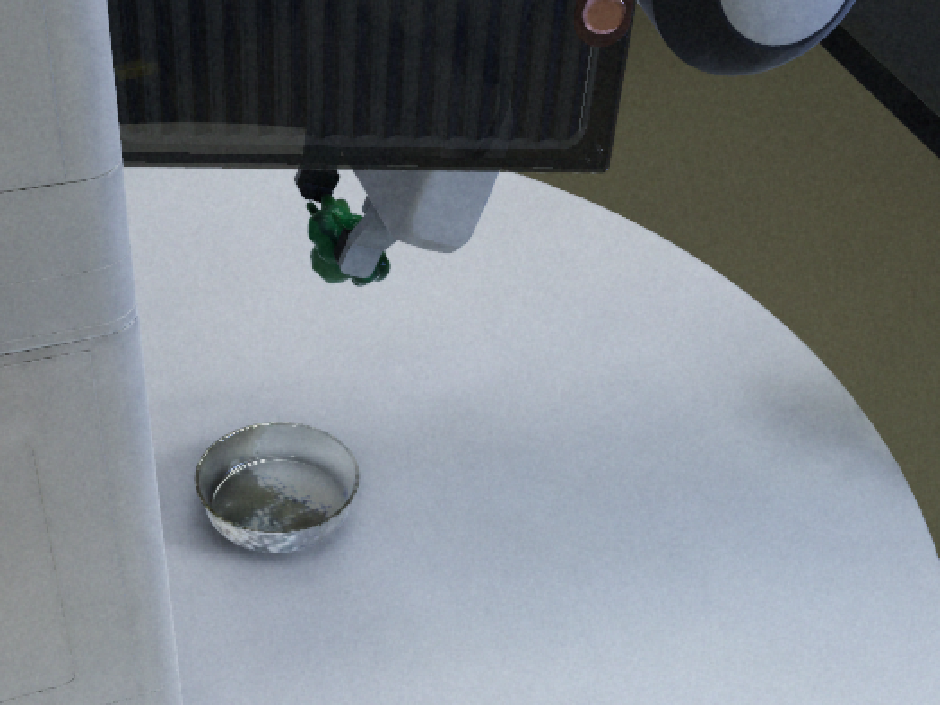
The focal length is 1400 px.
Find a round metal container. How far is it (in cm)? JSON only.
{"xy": [259, 485], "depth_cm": 83.7}
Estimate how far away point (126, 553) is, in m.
0.578
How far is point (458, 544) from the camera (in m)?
0.815
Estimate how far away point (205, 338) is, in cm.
94.5
